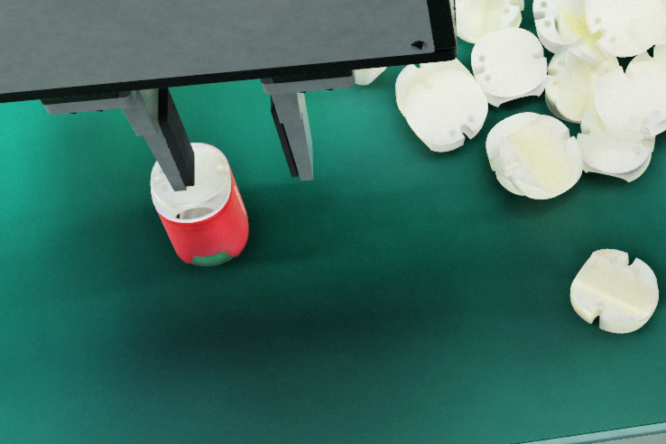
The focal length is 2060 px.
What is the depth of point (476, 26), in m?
0.73
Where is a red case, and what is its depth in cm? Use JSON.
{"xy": [208, 245], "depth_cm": 69.6}
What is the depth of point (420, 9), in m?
0.55
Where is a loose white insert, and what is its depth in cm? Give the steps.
Pixel: (446, 115)
Edges: (415, 132), (480, 86)
Size in pixels = √((480 - 415)² + (132 - 86)²) = 80 px
Physical size ≈ 2.8 cm
Depth = focal length · physical size / size in pixels = 2060 · 2.8 / 80 = 72.1 cm
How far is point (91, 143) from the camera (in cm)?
74.3
